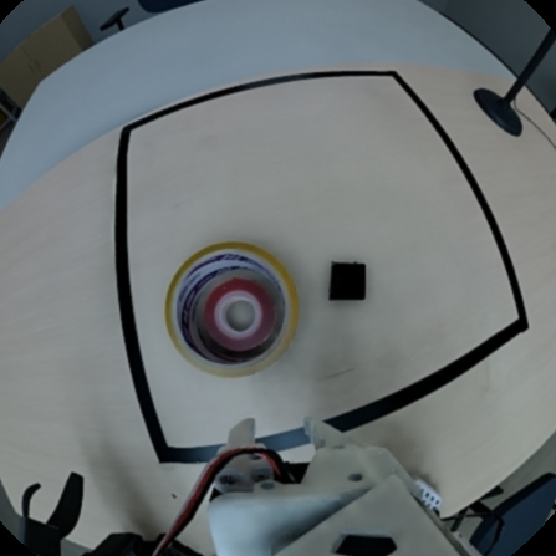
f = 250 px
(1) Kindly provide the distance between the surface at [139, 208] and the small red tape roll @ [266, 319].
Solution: 0.180 metres.
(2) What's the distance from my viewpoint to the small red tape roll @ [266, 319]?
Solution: 0.191 metres.
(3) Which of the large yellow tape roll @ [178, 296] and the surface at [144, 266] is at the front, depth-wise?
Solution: The large yellow tape roll @ [178, 296].
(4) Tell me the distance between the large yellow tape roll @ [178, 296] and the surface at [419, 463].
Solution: 0.265 metres.
